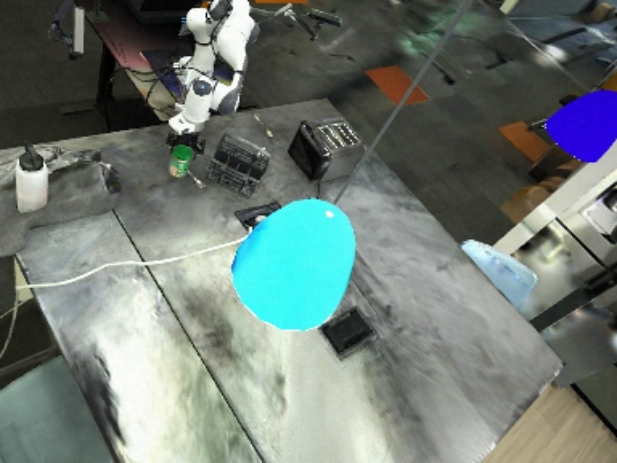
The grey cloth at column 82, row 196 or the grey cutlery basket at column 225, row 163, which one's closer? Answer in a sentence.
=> Pretty sure it's the grey cloth.
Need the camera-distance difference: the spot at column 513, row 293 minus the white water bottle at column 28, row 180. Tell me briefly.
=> Around 1.26 metres deeper.
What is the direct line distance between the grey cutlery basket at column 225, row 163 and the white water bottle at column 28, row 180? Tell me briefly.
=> roughly 0.75 metres
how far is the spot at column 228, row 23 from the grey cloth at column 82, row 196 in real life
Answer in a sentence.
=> They're about 0.84 metres apart.
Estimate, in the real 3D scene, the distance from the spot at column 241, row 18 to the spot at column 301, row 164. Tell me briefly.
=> Straight line: 0.71 metres.
